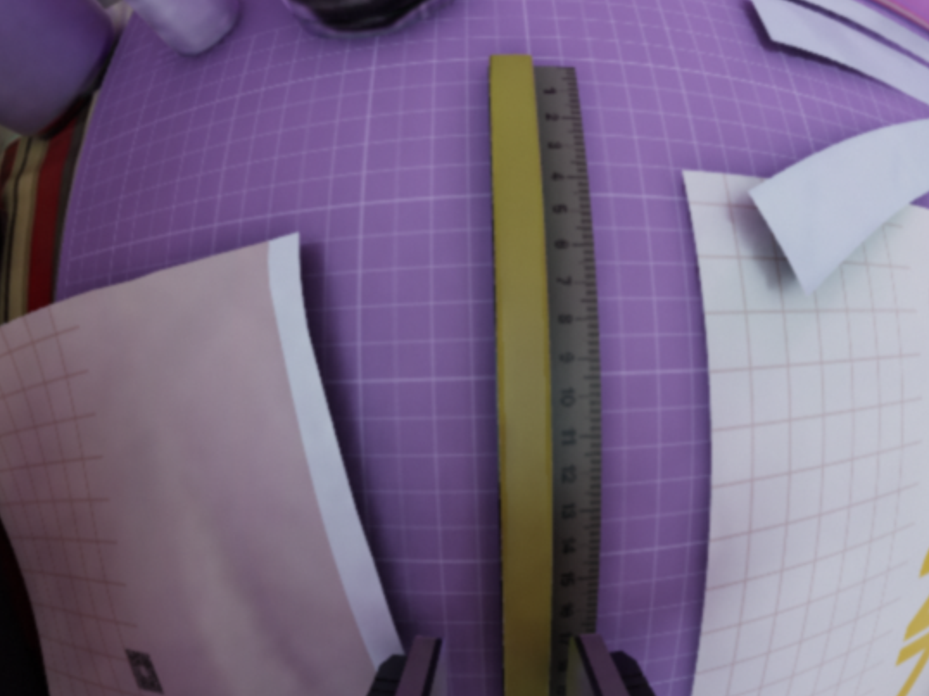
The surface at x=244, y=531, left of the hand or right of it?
Left.
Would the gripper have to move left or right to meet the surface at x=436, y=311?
Left.
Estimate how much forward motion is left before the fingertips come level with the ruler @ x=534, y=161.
1.5 centimeters.
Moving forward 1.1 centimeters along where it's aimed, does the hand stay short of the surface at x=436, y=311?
Yes.
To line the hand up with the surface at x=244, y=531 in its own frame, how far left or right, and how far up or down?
7.5 centimeters left, 2.7 centimeters up.
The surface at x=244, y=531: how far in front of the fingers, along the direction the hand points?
2.1 centimeters.
